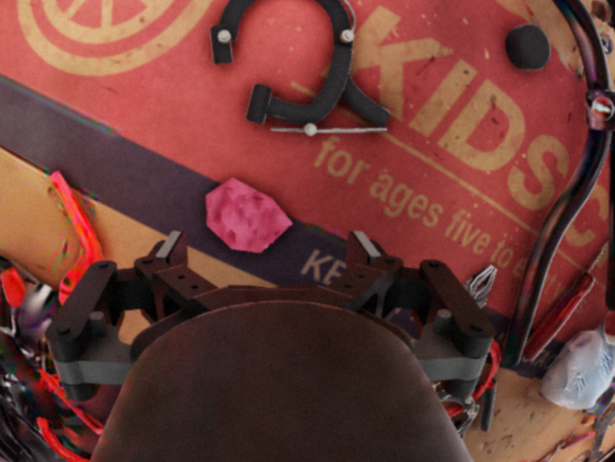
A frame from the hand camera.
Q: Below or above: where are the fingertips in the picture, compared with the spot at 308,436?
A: above
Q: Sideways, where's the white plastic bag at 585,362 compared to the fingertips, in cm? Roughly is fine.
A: right: 36 cm
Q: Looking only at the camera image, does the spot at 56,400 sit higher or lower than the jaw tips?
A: lower
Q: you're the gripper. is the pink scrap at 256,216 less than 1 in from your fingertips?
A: no
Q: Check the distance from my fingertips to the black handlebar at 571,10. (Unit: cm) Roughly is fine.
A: 28 cm
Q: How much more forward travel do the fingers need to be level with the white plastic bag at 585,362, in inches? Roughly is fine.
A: 1 in
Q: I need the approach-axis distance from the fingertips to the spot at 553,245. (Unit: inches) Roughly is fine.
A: 1 in
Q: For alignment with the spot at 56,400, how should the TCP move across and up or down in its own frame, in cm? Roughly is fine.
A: left: 19 cm, down: 17 cm
